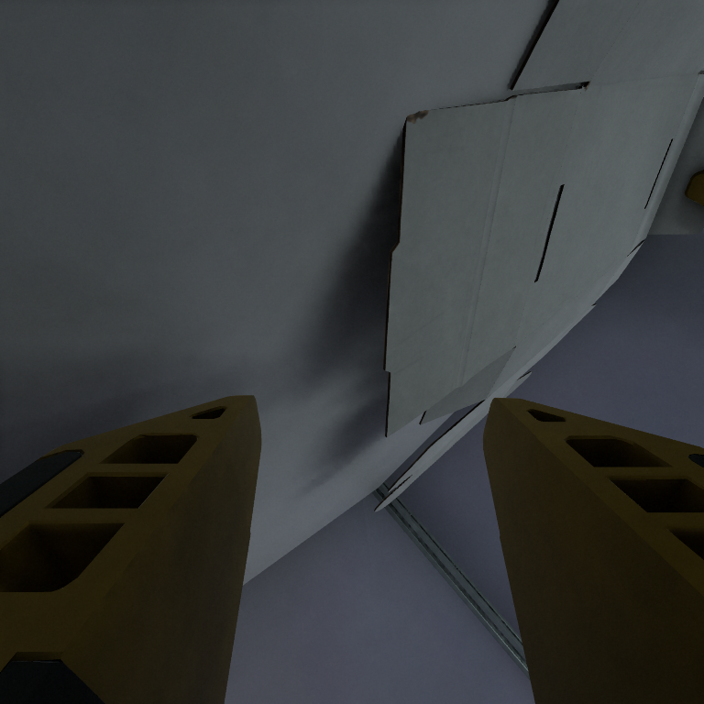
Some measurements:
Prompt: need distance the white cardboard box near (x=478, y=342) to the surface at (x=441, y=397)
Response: about 25 mm

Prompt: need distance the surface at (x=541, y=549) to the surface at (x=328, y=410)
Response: about 141 mm

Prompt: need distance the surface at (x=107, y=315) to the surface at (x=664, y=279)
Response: about 872 mm

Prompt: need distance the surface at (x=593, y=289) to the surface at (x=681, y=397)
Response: about 617 mm

